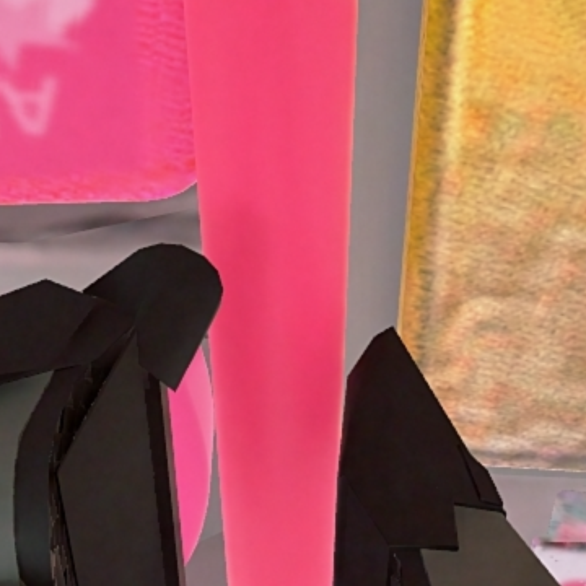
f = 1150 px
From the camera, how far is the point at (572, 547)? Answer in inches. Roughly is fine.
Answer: Close to 8 inches.
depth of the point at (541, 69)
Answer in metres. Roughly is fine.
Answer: It's about 0.14 metres away.
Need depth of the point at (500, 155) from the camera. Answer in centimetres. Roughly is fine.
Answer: I'd say 14 centimetres.
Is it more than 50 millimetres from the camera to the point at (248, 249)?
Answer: yes
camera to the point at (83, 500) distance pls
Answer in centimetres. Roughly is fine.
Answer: It's roughly 9 centimetres from the lens.
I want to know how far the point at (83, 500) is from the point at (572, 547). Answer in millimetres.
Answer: Looks like 127 millimetres.
